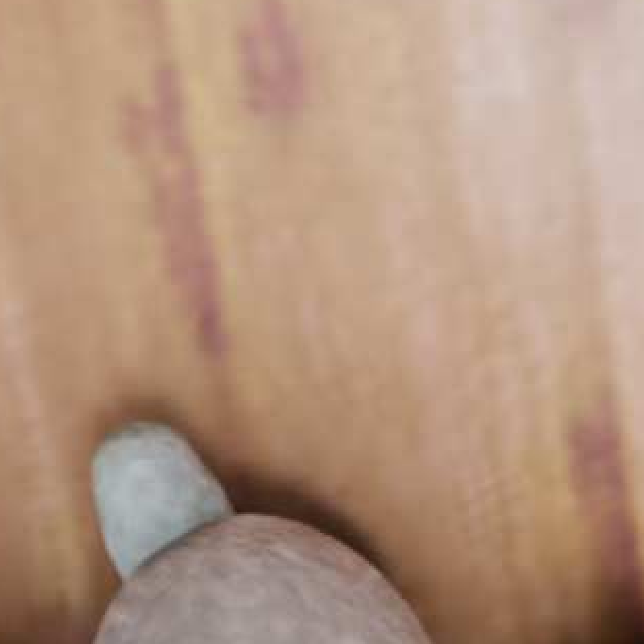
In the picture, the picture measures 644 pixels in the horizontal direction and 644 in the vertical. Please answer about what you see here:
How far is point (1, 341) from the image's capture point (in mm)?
184

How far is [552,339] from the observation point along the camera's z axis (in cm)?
17.9

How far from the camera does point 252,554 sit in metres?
0.156

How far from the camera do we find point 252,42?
171 mm

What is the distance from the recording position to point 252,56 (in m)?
0.171

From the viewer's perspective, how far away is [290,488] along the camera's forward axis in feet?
0.613

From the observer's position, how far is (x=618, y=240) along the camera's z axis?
0.573 ft

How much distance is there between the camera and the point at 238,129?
0.174 metres

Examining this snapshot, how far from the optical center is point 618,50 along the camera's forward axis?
0.168 m
